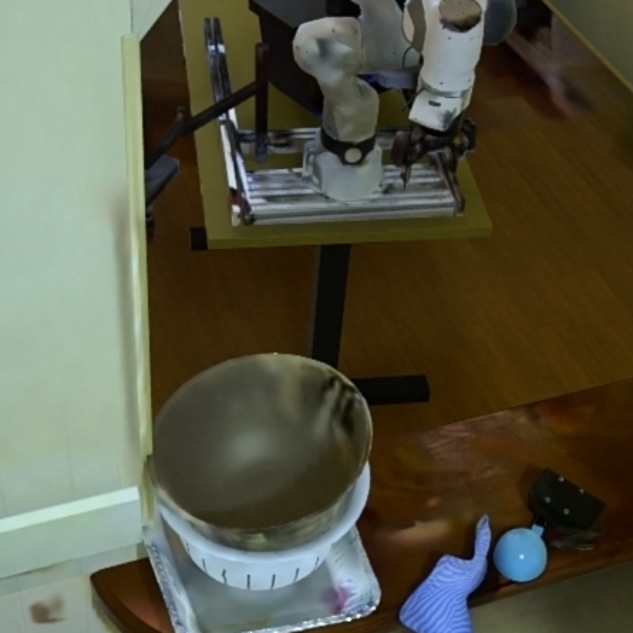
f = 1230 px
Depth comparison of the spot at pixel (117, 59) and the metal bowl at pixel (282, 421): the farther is the metal bowl at pixel (282, 421).
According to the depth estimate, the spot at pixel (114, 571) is 1.5 m from the camera.
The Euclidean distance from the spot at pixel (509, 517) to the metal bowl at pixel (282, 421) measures 0.3 m.
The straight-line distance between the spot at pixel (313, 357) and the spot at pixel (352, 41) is 0.9 m.
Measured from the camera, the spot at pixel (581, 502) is 1.6 m away.
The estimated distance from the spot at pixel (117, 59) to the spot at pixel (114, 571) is 0.7 m.
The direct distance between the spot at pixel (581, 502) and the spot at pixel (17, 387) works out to 0.8 m.
